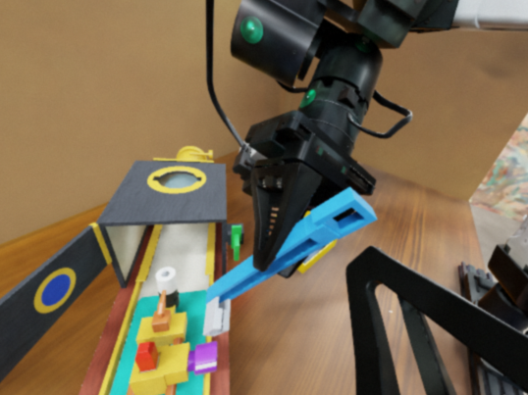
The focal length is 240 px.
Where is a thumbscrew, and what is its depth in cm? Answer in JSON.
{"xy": [199, 364], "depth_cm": 22.1}
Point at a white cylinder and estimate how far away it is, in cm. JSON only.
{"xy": [171, 278], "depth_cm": 26.3}
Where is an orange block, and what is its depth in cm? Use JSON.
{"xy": [157, 323], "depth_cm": 24.2}
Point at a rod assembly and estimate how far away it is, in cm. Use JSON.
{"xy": [166, 370], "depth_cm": 21.0}
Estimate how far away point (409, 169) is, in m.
0.892
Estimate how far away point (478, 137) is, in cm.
75.5
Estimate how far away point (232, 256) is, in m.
0.461
